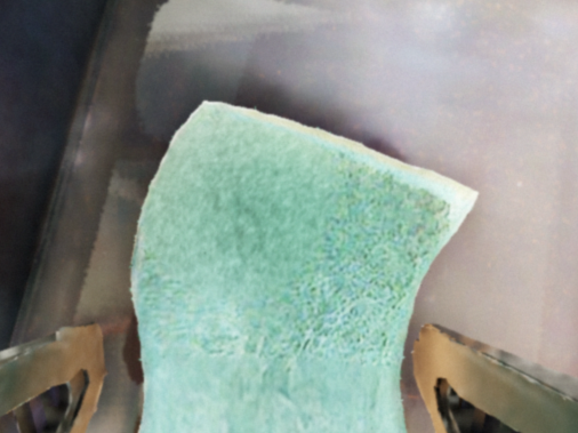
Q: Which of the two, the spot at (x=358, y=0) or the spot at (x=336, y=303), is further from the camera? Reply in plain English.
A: The spot at (x=358, y=0) is further.
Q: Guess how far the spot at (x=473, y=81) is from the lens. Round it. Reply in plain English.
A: 11 centimetres.
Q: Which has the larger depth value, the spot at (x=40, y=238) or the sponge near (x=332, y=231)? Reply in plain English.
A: That would be the spot at (x=40, y=238).
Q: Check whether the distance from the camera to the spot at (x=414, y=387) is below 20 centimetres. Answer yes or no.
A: Yes.
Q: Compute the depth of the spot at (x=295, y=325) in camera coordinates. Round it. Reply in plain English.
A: Depth: 7 centimetres.
